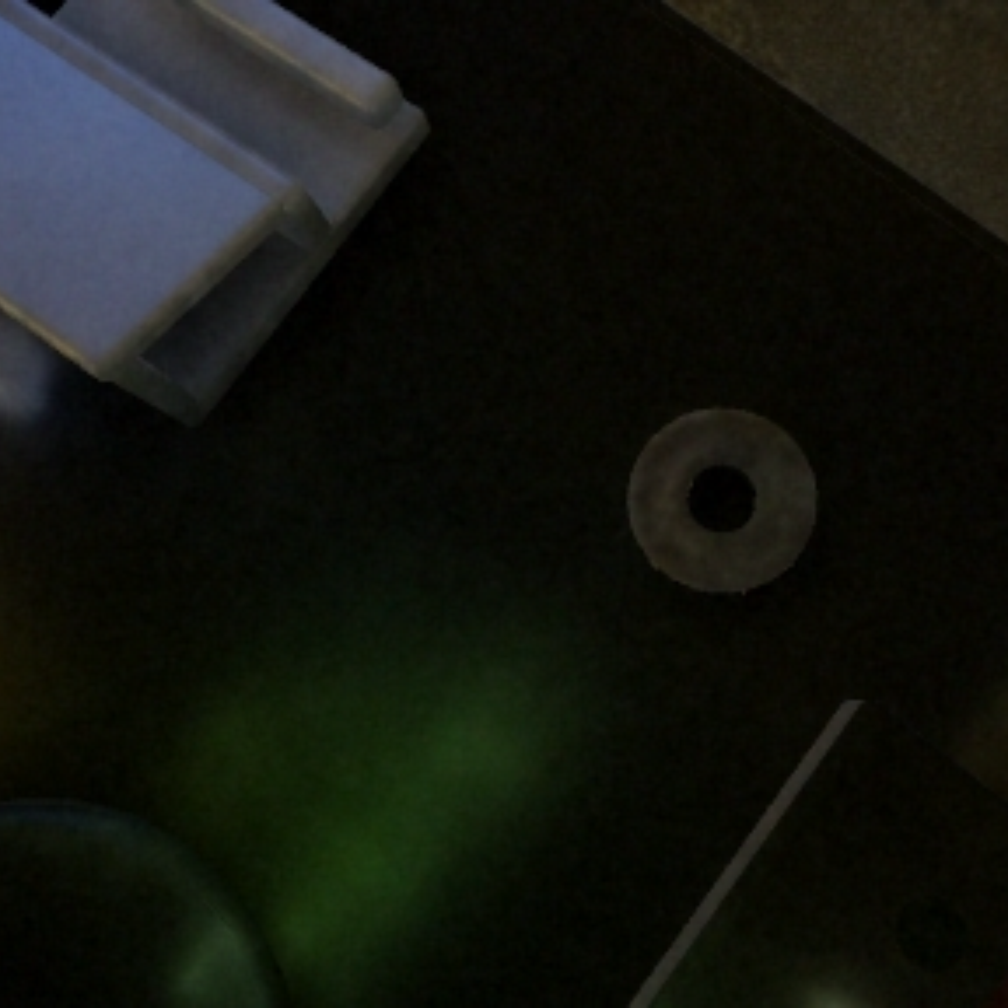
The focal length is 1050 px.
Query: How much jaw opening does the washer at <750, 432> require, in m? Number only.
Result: 0.019
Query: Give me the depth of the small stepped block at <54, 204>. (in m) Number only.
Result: 0.098
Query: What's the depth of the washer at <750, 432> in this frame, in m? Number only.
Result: 0.107
